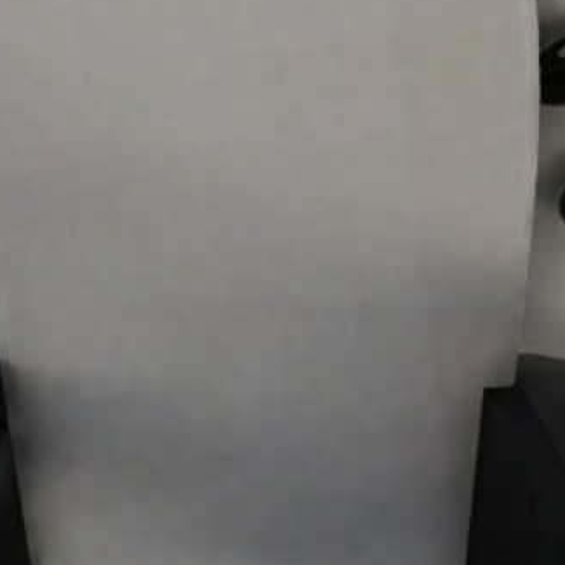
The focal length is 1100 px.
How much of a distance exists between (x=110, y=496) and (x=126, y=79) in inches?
1.25

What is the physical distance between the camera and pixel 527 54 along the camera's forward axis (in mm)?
64

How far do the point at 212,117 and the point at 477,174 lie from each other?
0.017 metres

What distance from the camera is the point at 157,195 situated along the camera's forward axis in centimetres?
6.8

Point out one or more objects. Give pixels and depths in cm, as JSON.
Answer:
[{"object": "white brush", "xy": [256, 101], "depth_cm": 6.5}]

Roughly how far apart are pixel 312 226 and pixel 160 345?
1.3 cm

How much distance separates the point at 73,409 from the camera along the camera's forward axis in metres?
0.076

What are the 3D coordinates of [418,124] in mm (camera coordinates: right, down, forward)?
(8, -9, 66)

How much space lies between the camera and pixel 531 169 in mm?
68

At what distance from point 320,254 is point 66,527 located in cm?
2.9

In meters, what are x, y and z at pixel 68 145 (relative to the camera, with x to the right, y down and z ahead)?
(-0.013, -0.008, 0.066)

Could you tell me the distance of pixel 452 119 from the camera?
0.215ft

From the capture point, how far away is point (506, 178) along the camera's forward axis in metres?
0.068

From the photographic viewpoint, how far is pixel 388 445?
78 mm

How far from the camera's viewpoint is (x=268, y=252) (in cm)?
7.0
